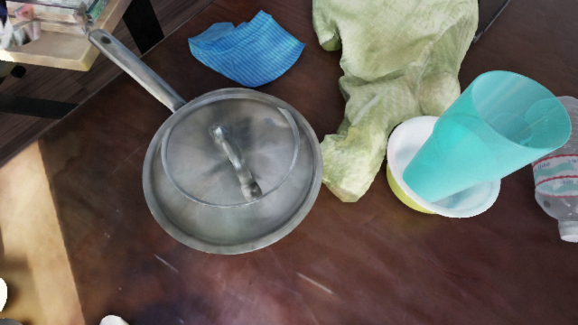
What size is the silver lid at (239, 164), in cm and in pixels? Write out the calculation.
Real size ≈ 19.2 cm
Endpoints: (169, 235), (295, 109)
Apparent size = √((295 − 169)² + (235 − 109)²) = 178 px
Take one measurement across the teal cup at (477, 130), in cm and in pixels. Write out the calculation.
Real size ≈ 8.7 cm
Endpoints: (459, 96), (502, 177)
Apparent size = √((502 − 459)² + (177 − 96)²) = 92 px
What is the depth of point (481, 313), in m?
0.317
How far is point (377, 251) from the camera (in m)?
0.344
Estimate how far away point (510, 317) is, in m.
0.316
